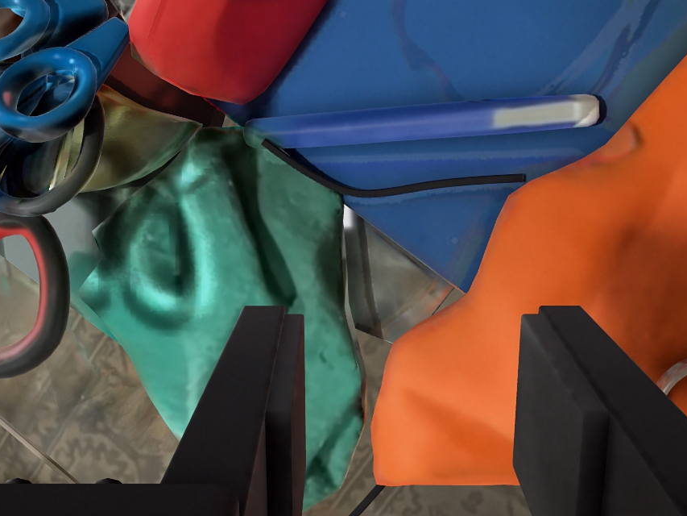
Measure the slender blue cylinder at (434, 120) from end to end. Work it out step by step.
Physical size ≈ 13.3 cm
Edge pixels: (243, 134), (599, 109)
Size in pixels = √((599 − 243)² + (134 − 109)²) = 357 px
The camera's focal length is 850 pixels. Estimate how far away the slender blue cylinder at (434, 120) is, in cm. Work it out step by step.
Depth = focal length × physical size / size in pixels = 850 × 13.3 / 357 = 31.7 cm
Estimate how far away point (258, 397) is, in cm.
10.0
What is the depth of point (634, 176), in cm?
28.5
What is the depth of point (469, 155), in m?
0.321
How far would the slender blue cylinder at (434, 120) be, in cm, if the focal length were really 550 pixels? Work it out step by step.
Depth = focal length × physical size / size in pixels = 550 × 13.3 / 357 = 20.5 cm
